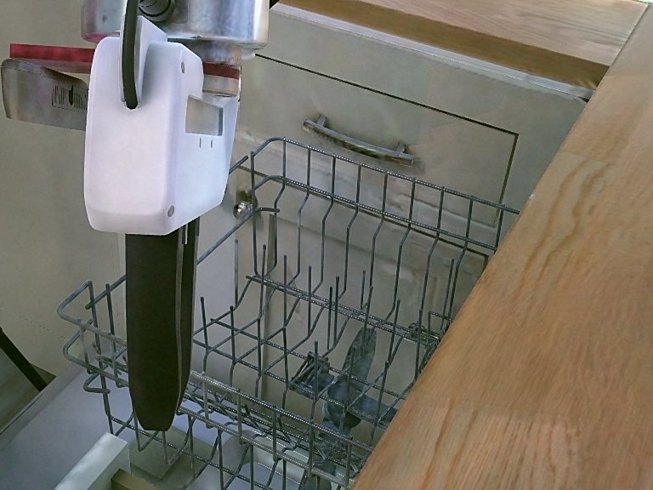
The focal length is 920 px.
1. Distance of point [251, 120] from the lens?
1.15 m
2. Range to point [322, 328]?
1.30 m
3. Tell which is farther away: point [329, 243] or point [82, 251].
Point [82, 251]
4. Please tell me the depth of point [90, 234] as seen from the camera.
1.43 m
5. What is the depth value of point [418, 253]?
1.14 m
6. In this picture, how far from the camera is point [266, 465]?
1.34 m
